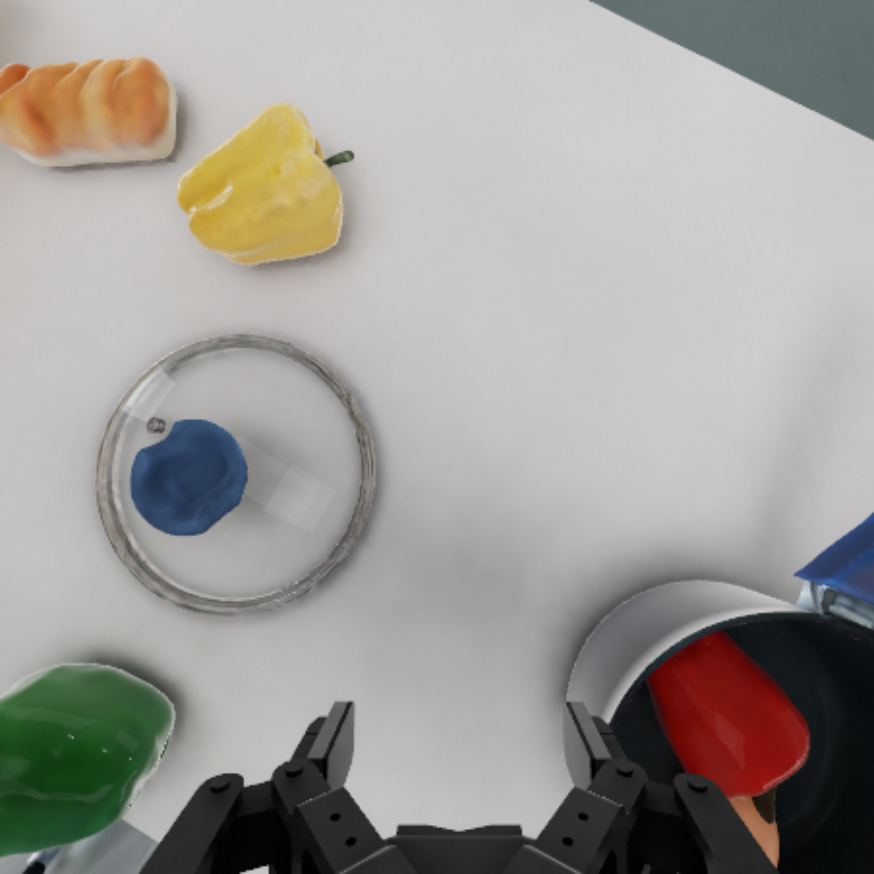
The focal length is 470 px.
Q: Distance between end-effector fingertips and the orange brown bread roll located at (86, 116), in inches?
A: It's 15 in.
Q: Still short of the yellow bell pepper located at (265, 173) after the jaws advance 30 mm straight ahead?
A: yes
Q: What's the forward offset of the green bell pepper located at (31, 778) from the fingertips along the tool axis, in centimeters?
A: 4 cm from the fingertips.
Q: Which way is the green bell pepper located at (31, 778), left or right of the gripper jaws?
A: I'm going with left.
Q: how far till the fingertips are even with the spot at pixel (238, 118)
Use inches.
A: Still 4 in.
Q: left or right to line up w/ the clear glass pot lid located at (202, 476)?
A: Left, I think.
